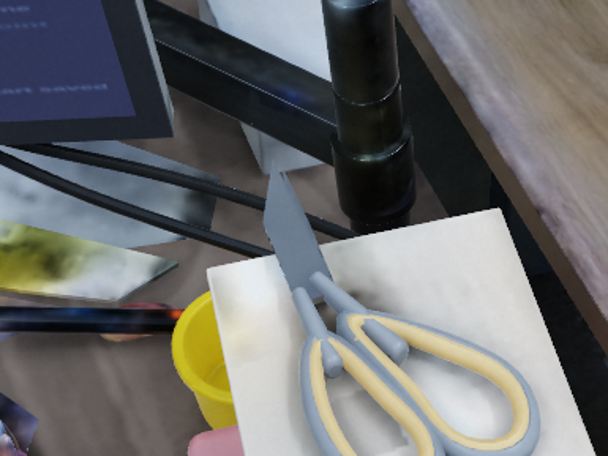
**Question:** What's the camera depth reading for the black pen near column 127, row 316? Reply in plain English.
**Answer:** The image puts the black pen near column 127, row 316 at a depth of 850 millimeters.

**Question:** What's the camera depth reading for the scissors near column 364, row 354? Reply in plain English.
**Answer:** The image puts the scissors near column 364, row 354 at a depth of 628 millimeters.

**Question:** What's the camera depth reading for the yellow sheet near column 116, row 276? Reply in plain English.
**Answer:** The image puts the yellow sheet near column 116, row 276 at a depth of 899 millimeters.

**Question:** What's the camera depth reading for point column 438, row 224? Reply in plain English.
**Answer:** The image puts point column 438, row 224 at a depth of 687 millimeters.

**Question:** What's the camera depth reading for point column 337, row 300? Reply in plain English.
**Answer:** The image puts point column 337, row 300 at a depth of 648 millimeters.

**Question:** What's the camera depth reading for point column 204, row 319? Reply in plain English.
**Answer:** The image puts point column 204, row 319 at a depth of 824 millimeters.

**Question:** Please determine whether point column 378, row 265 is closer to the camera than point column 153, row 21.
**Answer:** Yep.

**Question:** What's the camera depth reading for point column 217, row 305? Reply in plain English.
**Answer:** As far as I can tell, point column 217, row 305 is 662 millimeters from the camera.

